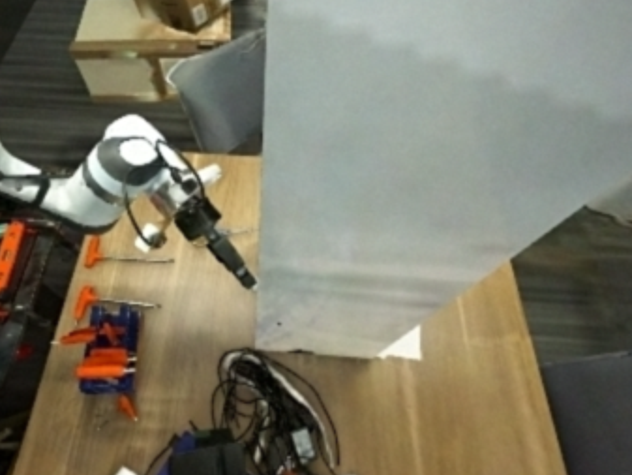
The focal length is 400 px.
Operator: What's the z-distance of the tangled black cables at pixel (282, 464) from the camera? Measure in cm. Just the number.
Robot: 83.9
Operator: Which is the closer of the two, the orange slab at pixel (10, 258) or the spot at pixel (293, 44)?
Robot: spot at pixel (293, 44)
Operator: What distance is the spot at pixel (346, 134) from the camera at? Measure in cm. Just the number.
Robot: 30.8
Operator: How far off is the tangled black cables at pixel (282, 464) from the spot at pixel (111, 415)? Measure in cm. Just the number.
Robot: 40.7
